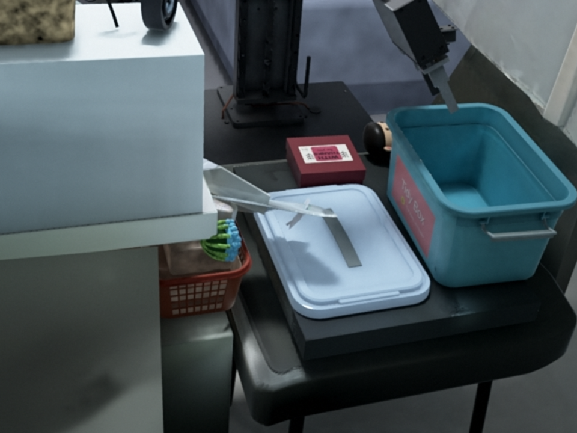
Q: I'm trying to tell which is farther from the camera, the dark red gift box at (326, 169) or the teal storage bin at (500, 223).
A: the dark red gift box
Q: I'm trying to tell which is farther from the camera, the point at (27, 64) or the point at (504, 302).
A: the point at (504, 302)
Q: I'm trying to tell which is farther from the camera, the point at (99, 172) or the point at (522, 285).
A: the point at (522, 285)
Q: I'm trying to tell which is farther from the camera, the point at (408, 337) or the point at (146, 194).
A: the point at (408, 337)
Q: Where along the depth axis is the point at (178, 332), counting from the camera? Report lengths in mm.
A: 1020 mm
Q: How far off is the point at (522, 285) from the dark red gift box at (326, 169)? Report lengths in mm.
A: 344 mm
